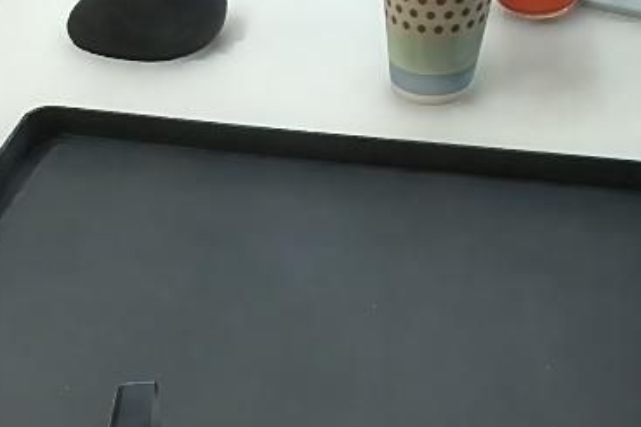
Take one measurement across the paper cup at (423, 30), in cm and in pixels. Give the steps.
Real size ≈ 6.6 cm
Edge pixels: (386, 29), (484, 32)
Apparent size = √((484 - 386)² + (32 - 29)²) = 98 px
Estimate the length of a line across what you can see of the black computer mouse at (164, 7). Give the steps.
Real size ≈ 12.4 cm
Edge pixels: (73, 7), (227, 7)
Apparent size = 227 - 73 = 154 px
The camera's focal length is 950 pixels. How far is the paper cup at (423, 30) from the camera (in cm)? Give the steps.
Depth = focal length × real size / apparent size = 950 × 6.6 / 98 = 64.0 cm
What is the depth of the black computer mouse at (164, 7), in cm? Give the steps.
Depth = focal length × real size / apparent size = 950 × 12.4 / 154 = 76.5 cm
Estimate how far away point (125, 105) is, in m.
0.70
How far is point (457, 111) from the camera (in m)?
0.67
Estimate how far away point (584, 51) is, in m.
0.71
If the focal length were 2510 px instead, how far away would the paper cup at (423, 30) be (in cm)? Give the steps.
Depth = focal length × real size / apparent size = 2510 × 6.6 / 98 = 169.0 cm
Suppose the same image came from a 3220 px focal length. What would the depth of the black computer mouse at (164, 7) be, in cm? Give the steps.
Depth = focal length × real size / apparent size = 3220 × 12.4 / 154 = 259.3 cm
